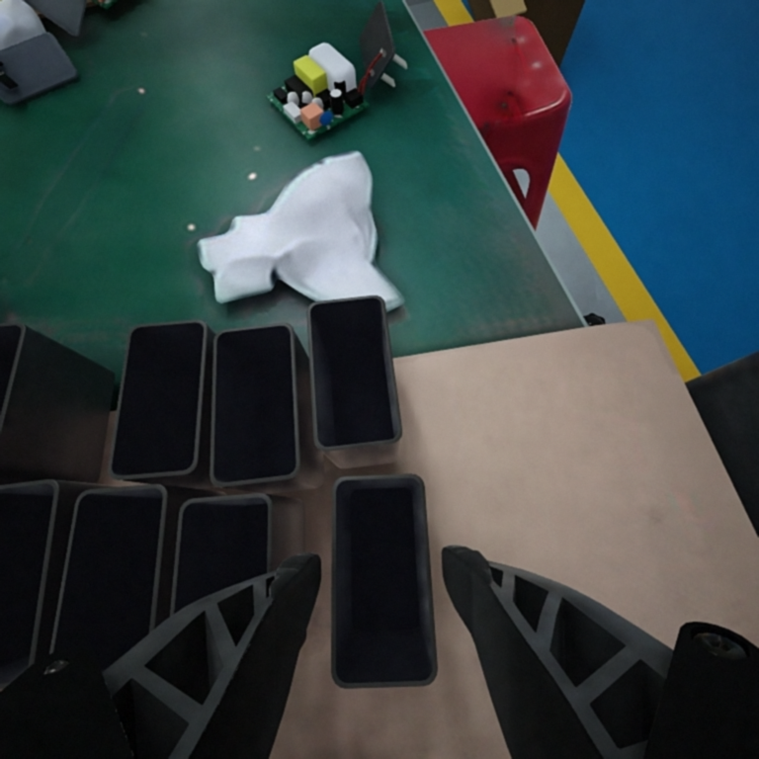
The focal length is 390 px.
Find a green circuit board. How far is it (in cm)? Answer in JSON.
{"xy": [311, 109], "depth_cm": 23.4}
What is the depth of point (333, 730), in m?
0.14
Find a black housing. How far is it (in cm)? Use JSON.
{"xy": [364, 591], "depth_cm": 15.1}
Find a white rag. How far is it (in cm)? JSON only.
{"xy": [330, 211], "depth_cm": 19.3}
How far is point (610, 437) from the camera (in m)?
0.17
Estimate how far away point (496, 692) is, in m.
0.07
